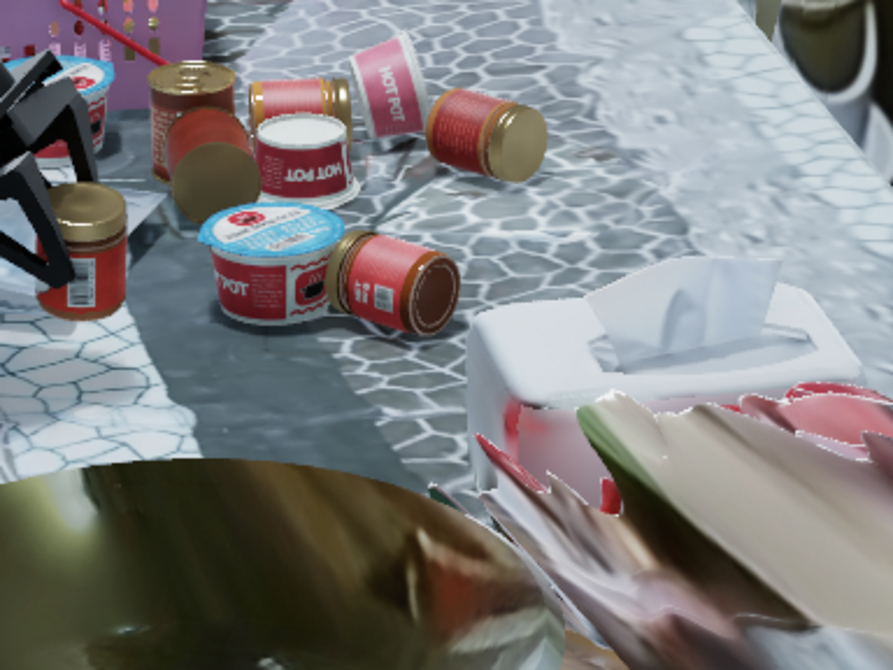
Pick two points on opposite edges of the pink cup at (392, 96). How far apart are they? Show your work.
Physical span ≈ 5.9 cm
Endpoints: (377, 44), (403, 134)
Span in the image = sqrt((403 - 377)^2 + (134 - 44)^2) = 94 px
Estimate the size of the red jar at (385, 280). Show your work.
Physical span ≈ 6.8 cm
Endpoints: (342, 266), (457, 303)
Span in the image = sqrt((457 - 342)^2 + (303 - 266)^2) = 121 px
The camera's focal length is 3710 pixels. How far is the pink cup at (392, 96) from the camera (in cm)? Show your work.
Depth = focal length * physical span / span in the image = 3710 * 5.9 / 94 = 232.9 cm
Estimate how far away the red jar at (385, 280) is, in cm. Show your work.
Depth = focal length * physical span / span in the image = 3710 * 6.8 / 121 = 208.5 cm
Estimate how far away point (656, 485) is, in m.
1.679
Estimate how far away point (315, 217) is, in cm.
211.7
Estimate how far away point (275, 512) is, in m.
1.772
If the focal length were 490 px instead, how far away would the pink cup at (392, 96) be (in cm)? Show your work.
Depth = focal length * physical span / span in the image = 490 * 5.9 / 94 = 30.8 cm
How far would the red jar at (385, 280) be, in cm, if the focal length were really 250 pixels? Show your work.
Depth = focal length * physical span / span in the image = 250 * 6.8 / 121 = 14.0 cm
